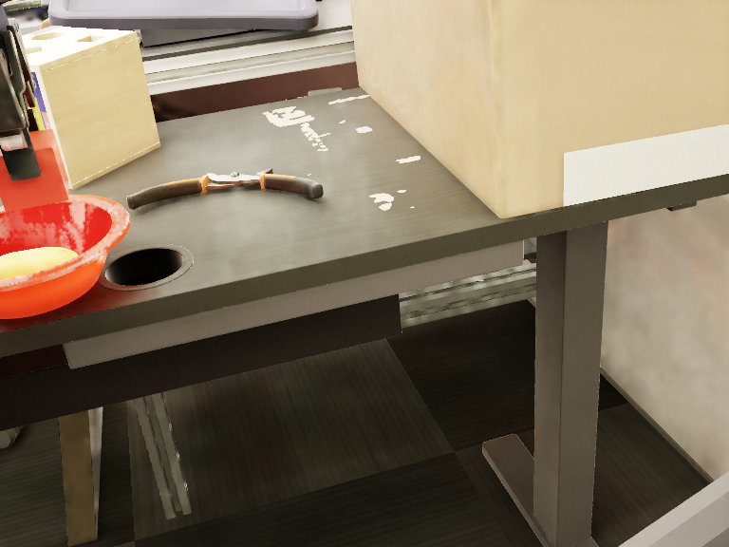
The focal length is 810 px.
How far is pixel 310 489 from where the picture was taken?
1.485 m

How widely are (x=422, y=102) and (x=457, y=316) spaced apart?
1.125 m

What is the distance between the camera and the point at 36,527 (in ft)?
4.802

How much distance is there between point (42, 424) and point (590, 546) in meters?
1.141

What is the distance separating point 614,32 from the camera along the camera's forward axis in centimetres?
68.0

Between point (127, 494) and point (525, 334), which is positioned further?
point (525, 334)

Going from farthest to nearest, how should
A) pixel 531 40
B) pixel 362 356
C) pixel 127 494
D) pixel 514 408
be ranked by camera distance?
1. pixel 362 356
2. pixel 514 408
3. pixel 127 494
4. pixel 531 40

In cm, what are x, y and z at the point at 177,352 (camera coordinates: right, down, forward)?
(-16.2, 6.9, 70.4)

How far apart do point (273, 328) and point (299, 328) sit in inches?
0.92

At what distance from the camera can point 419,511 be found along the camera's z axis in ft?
4.635

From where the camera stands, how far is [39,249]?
0.711 metres

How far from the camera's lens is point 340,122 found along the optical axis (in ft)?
3.342

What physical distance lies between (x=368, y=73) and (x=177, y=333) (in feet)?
1.771

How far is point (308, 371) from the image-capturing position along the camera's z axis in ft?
5.945

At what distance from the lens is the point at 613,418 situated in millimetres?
1580

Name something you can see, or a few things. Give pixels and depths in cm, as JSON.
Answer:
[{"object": "red block", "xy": [39, 189], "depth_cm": 62.2}, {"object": "pliers", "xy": [288, 185], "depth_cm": 82.6}]

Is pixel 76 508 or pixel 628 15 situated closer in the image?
pixel 628 15

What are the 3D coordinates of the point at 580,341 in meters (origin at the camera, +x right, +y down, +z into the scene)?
(0.292, 0.092, 1.098)
